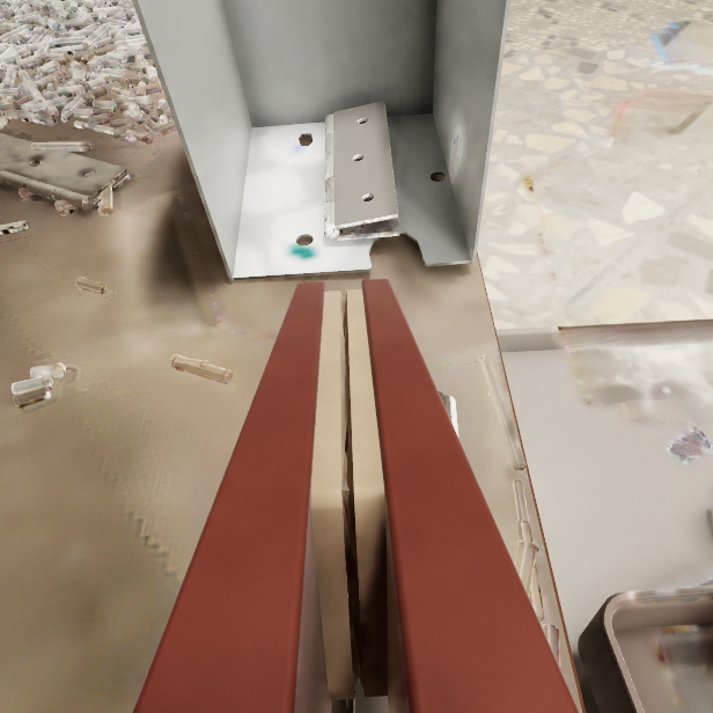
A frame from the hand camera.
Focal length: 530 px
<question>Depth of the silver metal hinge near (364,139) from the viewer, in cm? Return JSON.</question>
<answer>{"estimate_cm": 16.2}</answer>
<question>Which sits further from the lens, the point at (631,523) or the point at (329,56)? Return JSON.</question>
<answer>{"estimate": "point at (631,523)"}</answer>
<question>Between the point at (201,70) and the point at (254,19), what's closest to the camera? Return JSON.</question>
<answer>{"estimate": "point at (201,70)"}</answer>
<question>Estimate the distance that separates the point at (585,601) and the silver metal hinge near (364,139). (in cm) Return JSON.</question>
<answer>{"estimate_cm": 22.0}</answer>
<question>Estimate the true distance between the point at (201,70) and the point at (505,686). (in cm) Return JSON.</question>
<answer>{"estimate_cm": 13.9}</answer>
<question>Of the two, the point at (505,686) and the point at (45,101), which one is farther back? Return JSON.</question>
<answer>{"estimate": "point at (45,101)"}</answer>
